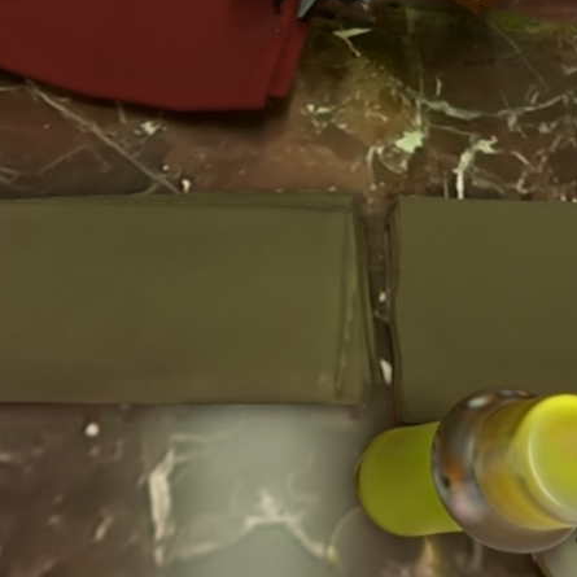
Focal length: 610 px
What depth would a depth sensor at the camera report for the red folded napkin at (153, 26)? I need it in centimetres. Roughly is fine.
roughly 40 centimeters
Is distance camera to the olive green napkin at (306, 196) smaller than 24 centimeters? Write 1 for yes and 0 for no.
0
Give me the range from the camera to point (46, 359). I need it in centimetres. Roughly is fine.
roughly 33 centimeters
